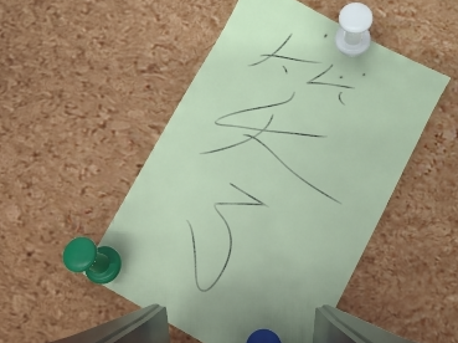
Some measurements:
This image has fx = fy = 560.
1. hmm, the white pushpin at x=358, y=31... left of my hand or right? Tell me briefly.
My answer: right.
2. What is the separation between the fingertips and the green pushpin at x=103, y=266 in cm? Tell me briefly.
My estimate: 3.1 cm.
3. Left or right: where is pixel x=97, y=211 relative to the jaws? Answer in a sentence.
That's left.
